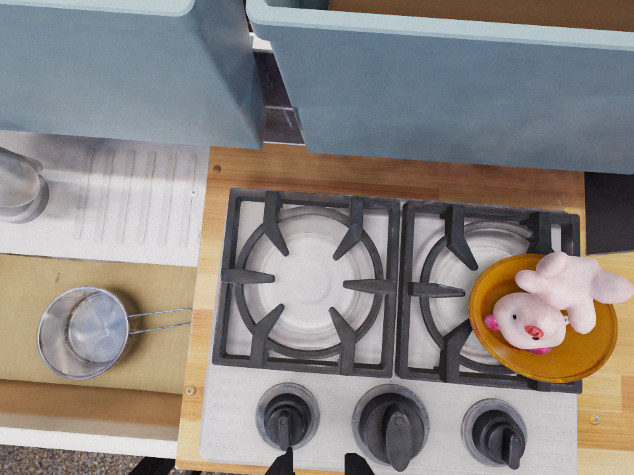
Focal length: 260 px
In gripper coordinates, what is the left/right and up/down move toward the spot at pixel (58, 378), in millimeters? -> 299 mm to the left, 23 mm down
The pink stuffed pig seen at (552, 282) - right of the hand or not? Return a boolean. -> True
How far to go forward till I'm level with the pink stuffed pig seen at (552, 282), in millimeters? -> Approx. 17 mm
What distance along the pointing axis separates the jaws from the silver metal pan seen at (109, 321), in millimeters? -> Approx. 173 mm
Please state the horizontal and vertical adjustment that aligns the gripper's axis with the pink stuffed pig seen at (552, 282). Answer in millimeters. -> 138 mm to the right, 95 mm up
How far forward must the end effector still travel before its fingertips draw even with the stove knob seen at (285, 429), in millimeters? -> Approx. 46 mm
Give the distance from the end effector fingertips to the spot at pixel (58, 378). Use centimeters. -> Approx. 34 cm
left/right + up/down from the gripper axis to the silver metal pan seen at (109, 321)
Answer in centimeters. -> 24 cm to the left, 4 cm up
